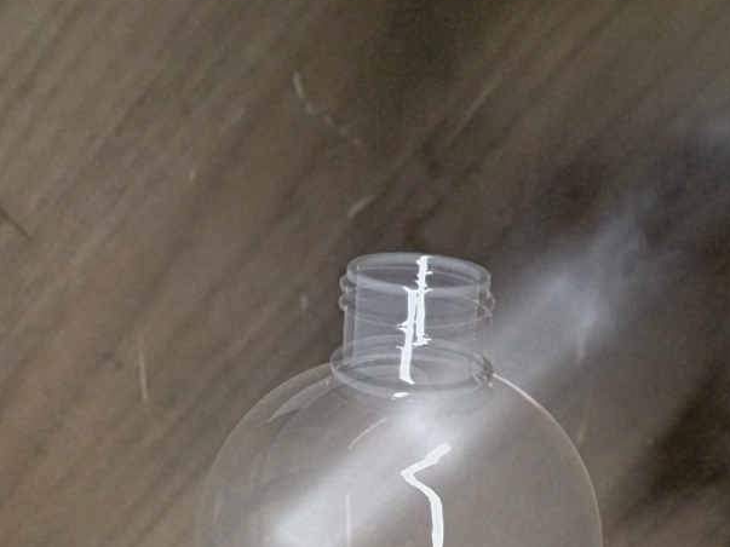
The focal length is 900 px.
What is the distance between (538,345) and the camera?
0.595 feet

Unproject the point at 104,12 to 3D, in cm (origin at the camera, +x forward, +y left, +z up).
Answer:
(18.7, 5.2, 5.2)

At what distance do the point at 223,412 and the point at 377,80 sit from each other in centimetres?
8.0

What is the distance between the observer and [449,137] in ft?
0.577

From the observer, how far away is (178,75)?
0.611 feet

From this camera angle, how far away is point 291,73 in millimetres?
181

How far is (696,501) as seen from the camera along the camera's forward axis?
0.593ft

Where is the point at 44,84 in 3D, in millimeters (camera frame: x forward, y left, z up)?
(194, 66, 39)

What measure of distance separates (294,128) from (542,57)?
0.051 meters

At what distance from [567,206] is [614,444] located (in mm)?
51

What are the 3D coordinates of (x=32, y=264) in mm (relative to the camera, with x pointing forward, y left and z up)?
(205, 73, 2)

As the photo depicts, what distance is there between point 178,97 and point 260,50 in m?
0.020

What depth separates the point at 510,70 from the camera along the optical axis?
0.170m

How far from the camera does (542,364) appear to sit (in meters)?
0.182

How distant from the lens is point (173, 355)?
20.2 cm

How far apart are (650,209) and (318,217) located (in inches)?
2.60

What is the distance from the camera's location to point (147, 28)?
0.186 m

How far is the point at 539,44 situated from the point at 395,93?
29 millimetres
